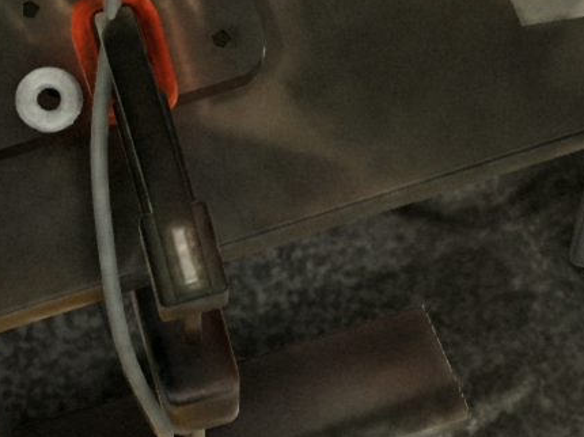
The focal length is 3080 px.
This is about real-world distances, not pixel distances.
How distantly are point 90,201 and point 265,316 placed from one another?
850mm

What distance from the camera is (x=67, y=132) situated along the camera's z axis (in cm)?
89.8

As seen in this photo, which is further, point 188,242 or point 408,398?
point 408,398

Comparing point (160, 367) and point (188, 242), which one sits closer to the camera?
point (188, 242)

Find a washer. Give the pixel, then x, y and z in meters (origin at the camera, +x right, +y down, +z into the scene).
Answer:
(49, 121), at (-0.070, -0.028, 0.891)

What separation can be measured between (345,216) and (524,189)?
0.864 m

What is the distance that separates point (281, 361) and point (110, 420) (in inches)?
3.96

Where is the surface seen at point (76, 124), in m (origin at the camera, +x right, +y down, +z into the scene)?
(-0.063, -0.027, 0.894)

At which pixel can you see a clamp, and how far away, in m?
(189, 363), 0.930 m

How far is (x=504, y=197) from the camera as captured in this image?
177.0 centimetres

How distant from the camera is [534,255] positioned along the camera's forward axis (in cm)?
176.2

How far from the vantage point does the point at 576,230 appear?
5.708 feet

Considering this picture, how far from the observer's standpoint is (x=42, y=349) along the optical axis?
5.706 feet

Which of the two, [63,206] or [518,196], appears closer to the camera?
[63,206]

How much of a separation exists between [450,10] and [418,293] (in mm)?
844

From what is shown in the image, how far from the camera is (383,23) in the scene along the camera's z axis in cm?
91.6

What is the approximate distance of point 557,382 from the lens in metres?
1.745

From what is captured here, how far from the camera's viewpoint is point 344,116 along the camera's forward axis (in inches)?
35.81

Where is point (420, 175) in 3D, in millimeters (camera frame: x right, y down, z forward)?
(38, -13, 906)
